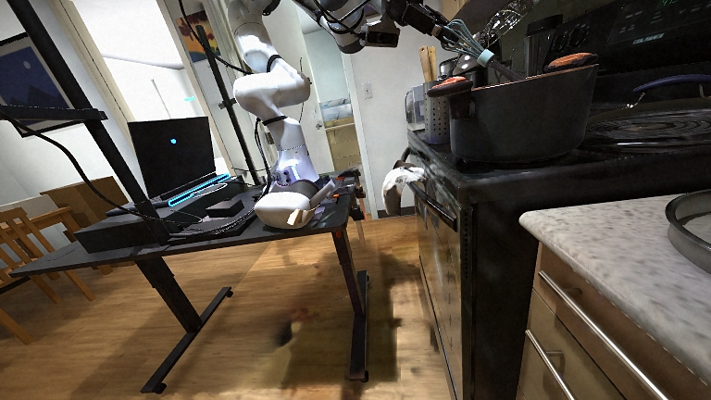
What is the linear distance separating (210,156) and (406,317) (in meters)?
1.285

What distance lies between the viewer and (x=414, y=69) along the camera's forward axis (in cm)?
170.1

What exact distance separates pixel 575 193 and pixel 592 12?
0.796m

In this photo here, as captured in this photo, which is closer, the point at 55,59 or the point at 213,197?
the point at 55,59

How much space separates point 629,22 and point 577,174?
646mm

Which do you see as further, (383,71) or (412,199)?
(412,199)

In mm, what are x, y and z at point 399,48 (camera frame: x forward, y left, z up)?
(1657, -332, 1142)

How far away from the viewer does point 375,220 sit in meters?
2.217

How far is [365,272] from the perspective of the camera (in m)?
1.432

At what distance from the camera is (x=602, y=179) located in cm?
32.2

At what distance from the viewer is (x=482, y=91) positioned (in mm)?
366

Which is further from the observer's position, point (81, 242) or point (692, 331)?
point (81, 242)

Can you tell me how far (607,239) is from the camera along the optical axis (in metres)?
0.255

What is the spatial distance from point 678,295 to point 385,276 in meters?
1.368

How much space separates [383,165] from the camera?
79.65 inches

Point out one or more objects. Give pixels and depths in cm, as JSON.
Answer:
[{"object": "pot lid", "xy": [643, 125], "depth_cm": 36.5}, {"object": "whisk", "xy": [491, 59], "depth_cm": 42.7}, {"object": "laptop computer", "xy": [175, 150], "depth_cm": 85.3}]

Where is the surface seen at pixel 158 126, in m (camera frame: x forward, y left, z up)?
(0.772, 0.692, 0.259)

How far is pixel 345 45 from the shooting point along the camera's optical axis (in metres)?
0.612
